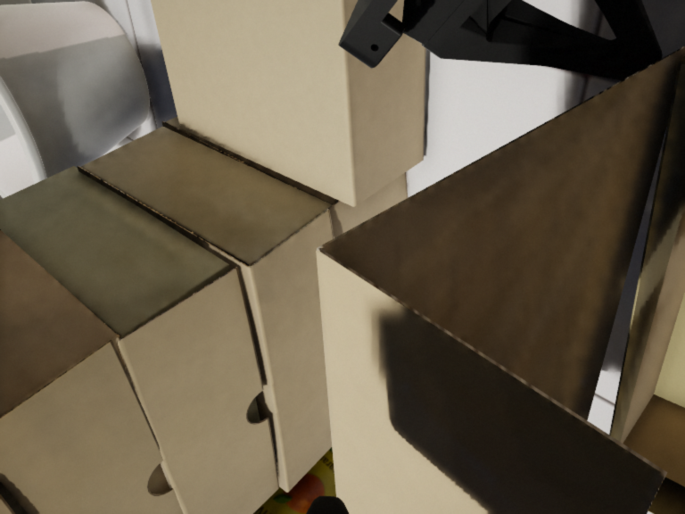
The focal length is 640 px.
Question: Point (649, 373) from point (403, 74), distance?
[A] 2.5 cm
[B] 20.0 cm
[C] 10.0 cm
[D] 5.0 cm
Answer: B

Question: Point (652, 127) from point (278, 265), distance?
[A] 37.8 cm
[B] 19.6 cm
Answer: B

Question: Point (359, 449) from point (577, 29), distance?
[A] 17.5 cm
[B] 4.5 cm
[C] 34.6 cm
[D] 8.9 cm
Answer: A

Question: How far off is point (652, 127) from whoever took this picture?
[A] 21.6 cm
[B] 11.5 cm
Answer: A

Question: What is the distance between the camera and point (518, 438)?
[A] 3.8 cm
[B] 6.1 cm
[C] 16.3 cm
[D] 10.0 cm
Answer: D

